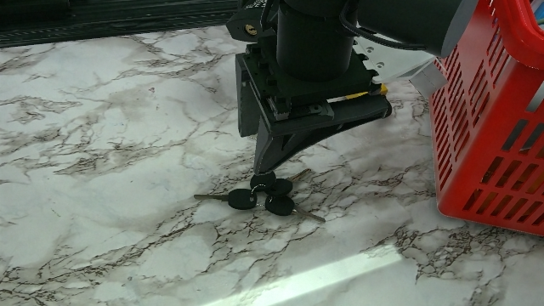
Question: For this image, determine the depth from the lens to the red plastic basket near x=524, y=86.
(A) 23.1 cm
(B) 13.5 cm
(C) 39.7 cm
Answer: C

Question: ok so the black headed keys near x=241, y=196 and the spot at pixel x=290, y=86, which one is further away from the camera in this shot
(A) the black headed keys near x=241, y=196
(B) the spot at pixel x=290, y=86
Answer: A

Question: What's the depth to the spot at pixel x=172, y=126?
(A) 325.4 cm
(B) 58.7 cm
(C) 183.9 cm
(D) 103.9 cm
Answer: B

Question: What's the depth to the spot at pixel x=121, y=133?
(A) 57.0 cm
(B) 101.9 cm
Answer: A

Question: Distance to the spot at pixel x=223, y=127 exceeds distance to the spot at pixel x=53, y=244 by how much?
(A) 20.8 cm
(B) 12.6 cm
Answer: B

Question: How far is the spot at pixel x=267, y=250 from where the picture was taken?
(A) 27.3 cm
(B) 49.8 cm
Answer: B

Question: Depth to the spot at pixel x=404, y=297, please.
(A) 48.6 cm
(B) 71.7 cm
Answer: A

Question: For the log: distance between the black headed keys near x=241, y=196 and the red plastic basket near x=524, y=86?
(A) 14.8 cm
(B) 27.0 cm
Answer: B

